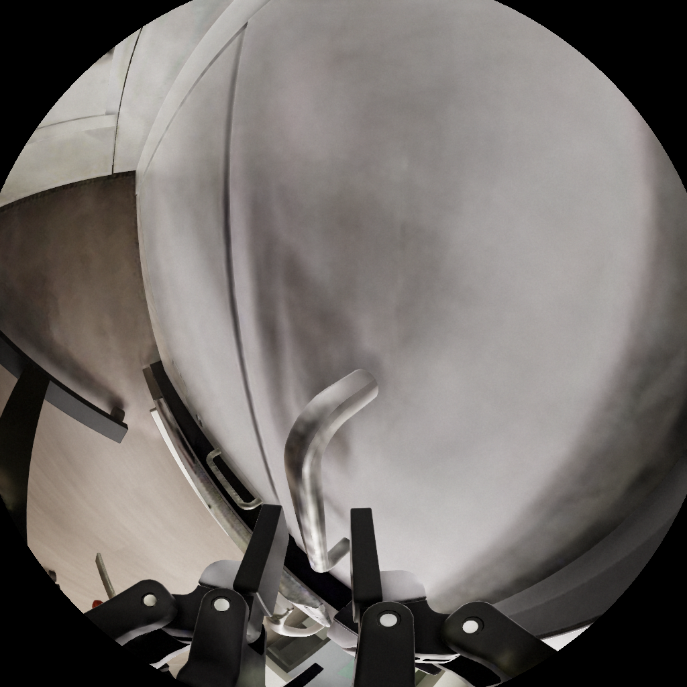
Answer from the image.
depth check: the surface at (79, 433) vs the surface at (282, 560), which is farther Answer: The surface at (79, 433)
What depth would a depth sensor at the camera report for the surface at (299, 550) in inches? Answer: About 8.9 inches
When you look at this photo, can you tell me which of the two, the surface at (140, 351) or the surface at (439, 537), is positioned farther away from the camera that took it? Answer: The surface at (140, 351)
